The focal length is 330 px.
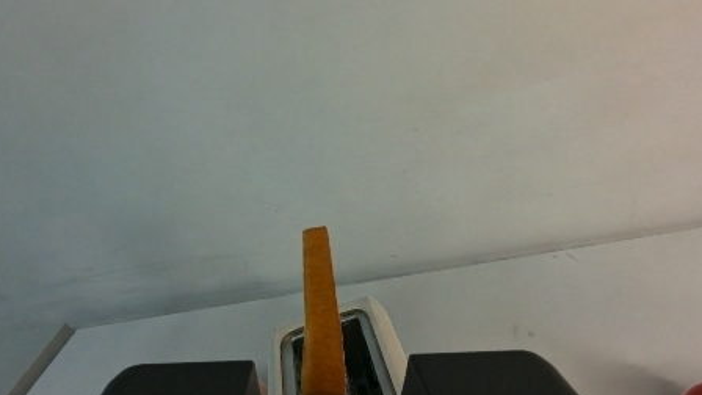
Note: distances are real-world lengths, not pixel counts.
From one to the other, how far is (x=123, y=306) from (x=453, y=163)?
0.706m

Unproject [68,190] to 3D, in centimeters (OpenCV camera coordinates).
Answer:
(-46.7, -1.2, 48.5)

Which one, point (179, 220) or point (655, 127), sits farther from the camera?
point (179, 220)

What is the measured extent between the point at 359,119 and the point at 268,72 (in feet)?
0.424

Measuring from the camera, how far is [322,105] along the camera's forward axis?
418 millimetres

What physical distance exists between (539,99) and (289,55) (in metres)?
0.305

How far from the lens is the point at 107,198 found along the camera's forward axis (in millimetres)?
494

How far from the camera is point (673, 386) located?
1.226 feet

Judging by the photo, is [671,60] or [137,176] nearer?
[671,60]

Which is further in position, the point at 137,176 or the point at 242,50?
the point at 137,176

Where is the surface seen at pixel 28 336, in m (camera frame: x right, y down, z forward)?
(-0.742, 0.317, 0.669)

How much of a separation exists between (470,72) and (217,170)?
0.362 m

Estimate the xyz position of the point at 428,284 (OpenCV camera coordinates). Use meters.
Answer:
(0.118, 0.139, 0.547)

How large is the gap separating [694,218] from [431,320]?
39.3cm

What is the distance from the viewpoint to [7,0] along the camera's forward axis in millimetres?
339

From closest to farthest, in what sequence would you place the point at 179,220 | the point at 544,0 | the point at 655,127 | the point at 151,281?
the point at 544,0 < the point at 655,127 < the point at 179,220 < the point at 151,281

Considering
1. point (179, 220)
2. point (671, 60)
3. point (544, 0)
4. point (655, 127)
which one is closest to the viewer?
point (544, 0)

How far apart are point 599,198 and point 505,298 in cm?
19.0

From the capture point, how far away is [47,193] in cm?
48.8

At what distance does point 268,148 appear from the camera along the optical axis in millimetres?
450

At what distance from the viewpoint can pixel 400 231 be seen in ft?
1.747

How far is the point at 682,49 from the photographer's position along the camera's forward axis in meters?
0.395

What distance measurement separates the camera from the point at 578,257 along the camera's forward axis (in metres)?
0.525
